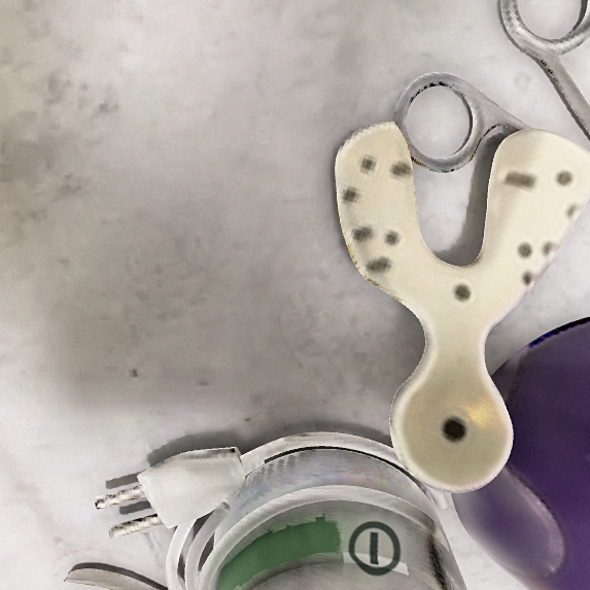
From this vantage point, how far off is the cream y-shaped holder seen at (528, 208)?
166 mm
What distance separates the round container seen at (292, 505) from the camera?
181 mm
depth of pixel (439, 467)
160 mm
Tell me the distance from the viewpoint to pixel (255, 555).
176 mm
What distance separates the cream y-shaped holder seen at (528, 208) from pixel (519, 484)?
87 mm
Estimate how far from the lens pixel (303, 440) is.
194 mm
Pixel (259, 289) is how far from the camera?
186 mm
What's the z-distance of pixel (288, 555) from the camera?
170 mm
